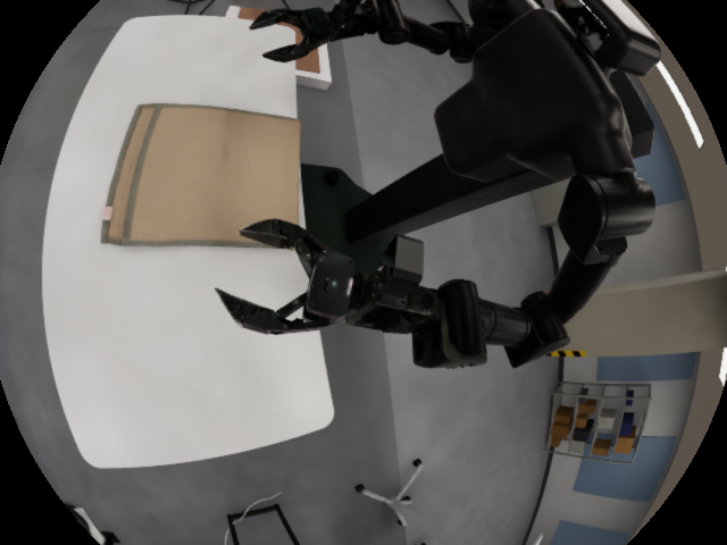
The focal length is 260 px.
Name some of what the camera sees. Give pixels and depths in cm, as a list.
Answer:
- brown fabric (218, 194): 44.4 cm

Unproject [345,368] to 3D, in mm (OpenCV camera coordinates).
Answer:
(-100, 545, 1412)

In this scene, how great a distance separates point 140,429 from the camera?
29.7 centimetres

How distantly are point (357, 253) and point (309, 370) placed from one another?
28.18 inches

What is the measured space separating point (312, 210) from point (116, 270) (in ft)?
2.70

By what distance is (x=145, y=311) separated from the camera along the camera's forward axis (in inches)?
13.84

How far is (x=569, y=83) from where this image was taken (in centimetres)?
20.3

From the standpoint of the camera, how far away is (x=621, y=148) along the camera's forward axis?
0.620 ft

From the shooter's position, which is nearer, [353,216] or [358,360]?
[353,216]

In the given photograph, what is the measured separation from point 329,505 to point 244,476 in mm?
623

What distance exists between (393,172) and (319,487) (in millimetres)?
2186

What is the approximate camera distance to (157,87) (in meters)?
0.37

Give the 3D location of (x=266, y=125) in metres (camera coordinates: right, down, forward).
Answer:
(-0.227, -0.343, 0.514)

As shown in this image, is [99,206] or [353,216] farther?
[353,216]

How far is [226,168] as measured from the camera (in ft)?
1.50

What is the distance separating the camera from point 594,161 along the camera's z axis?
221 mm

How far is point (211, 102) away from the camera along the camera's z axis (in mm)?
448

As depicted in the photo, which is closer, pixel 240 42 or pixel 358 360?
pixel 240 42
